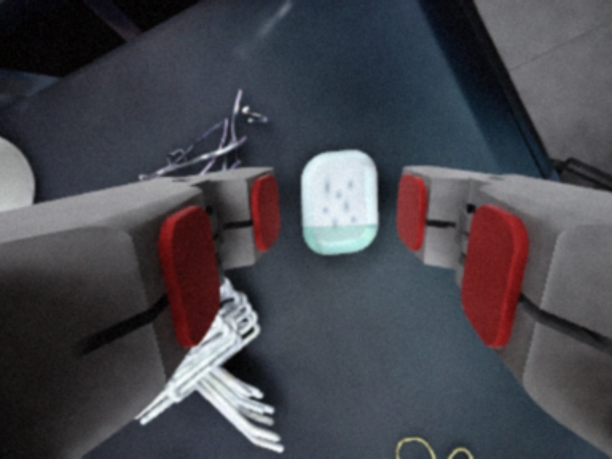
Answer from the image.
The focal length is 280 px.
Depth-wise, which is further back, the point at (580,35) or the point at (7,156)?
(A) the point at (7,156)
(B) the point at (580,35)
Answer:
B
Could you check if the point at (48,298) is closer to the camera than 3 cm?
(A) Yes
(B) No
Answer:
B
camera to the point at (134,394) distance pls
(A) 3.8 cm
(B) 5.5 cm
(C) 2.6 cm
Answer:
B
Where along the depth axis is the point at (58,263), counting from the camera?
(A) 2.9 cm
(B) 4.3 cm
Answer:
B
Which has the larger distance to the camera, the point at (172,345) or the point at (244,233)?
(A) the point at (244,233)
(B) the point at (172,345)
Answer:
A
